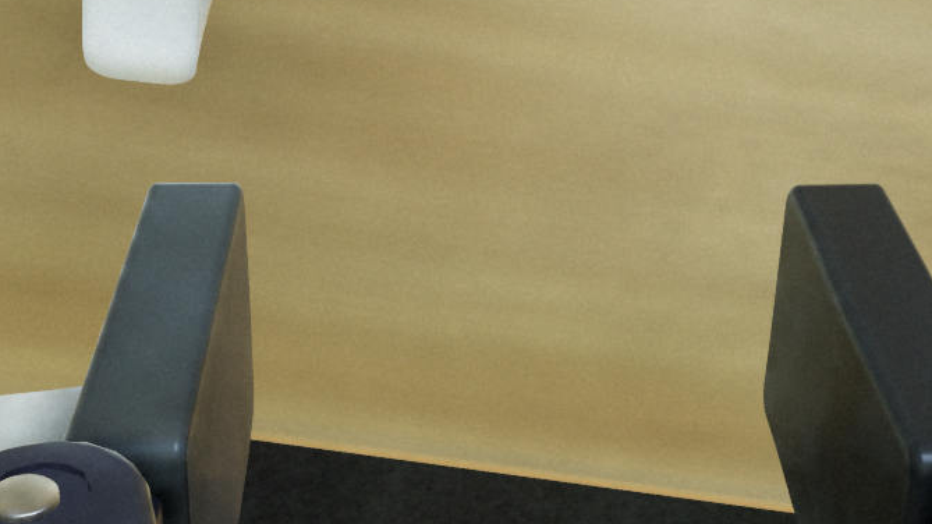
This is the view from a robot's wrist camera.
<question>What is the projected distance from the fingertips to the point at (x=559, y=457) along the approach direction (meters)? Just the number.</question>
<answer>0.176</answer>
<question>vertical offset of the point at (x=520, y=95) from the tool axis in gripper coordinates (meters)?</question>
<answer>down by 0.054</answer>
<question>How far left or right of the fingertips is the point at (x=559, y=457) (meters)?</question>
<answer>right by 0.023</answer>
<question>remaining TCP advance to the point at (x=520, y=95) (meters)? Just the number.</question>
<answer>0.167</answer>
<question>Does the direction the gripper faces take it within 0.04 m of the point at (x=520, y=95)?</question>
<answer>No.</answer>
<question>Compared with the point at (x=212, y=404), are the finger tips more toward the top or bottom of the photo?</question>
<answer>Top.</answer>
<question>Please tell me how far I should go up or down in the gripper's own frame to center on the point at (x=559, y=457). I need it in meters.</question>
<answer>down by 0.144</answer>
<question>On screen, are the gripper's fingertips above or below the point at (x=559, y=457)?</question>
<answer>Above.</answer>
